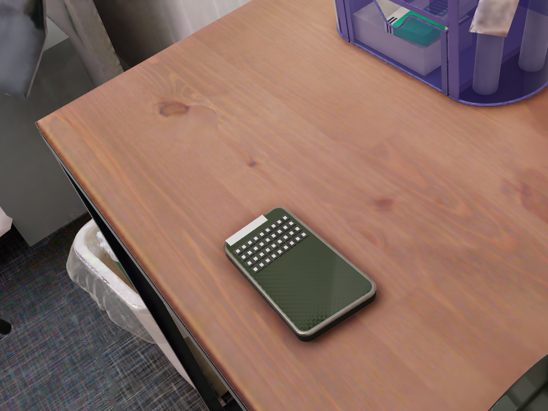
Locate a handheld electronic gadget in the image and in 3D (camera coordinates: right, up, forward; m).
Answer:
(276, 243), at (0.002, -0.026, 0.464)

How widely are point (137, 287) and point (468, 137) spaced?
46.0cm

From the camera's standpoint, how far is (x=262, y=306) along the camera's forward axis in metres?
0.45

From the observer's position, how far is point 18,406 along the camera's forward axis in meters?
1.31

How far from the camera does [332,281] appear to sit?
0.43 meters

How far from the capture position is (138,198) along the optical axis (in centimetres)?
54.0

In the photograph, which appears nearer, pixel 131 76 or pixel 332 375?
pixel 332 375

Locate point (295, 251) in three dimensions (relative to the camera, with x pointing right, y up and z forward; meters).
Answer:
(0.015, -0.031, 0.456)

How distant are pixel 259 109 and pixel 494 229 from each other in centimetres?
23.1

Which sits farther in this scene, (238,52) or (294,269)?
(238,52)

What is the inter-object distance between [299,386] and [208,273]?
4.41 inches

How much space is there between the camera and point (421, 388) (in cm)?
38.5

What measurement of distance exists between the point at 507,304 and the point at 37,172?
1297mm

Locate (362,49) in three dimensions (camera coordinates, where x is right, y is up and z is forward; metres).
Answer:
(0.080, 0.141, 0.612)

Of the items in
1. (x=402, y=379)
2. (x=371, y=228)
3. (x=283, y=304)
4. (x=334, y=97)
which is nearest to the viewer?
(x=402, y=379)

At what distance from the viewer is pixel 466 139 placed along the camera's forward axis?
0.51m

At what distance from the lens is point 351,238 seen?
46.8 centimetres

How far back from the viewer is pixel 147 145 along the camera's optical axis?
583 millimetres
